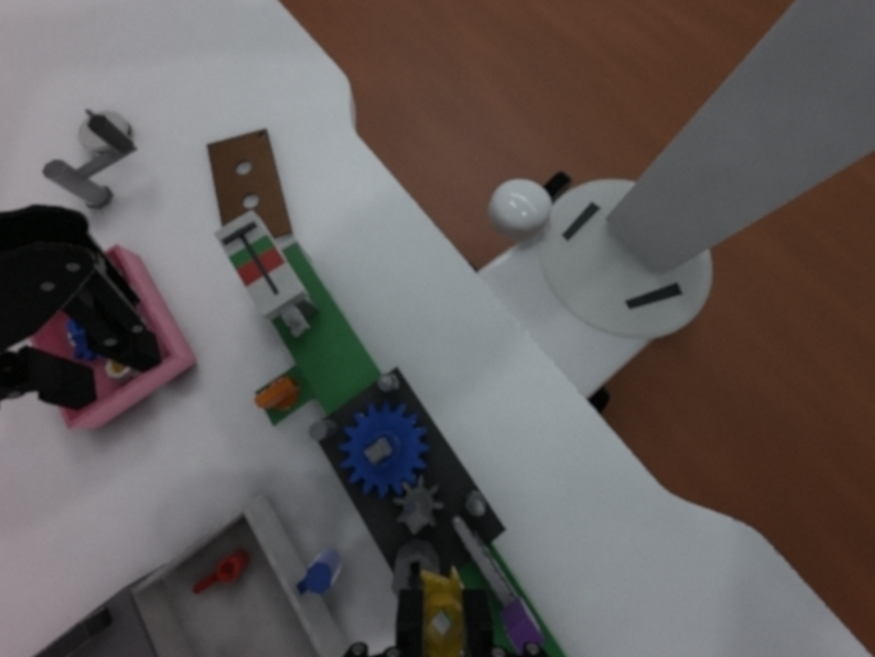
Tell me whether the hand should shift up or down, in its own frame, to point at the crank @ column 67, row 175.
up

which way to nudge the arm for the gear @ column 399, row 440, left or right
left

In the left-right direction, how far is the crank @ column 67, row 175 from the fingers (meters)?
left 0.267 m

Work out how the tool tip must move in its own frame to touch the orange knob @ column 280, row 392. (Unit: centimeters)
left 8.8 cm, up 6.5 cm and forward 7.2 cm

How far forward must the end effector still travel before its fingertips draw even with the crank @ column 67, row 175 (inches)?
roughly 4.8 in

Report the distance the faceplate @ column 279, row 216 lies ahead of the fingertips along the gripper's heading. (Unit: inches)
roughly 5.9 in

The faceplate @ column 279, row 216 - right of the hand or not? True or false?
false

